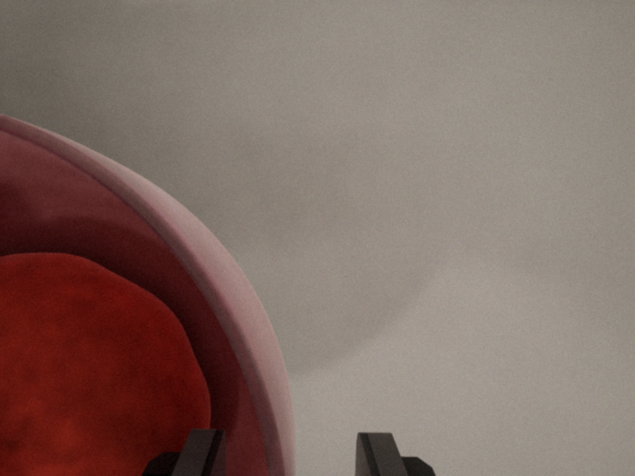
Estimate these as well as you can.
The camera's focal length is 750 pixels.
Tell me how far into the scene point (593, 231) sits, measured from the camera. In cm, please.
26.3
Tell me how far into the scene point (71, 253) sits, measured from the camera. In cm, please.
20.7
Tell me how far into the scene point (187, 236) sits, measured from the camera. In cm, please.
13.4
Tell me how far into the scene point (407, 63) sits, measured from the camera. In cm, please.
27.1
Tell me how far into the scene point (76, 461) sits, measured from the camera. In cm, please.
15.3
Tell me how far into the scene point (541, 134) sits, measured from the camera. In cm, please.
26.3
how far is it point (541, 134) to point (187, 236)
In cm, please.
16.8
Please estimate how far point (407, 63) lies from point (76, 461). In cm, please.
17.9
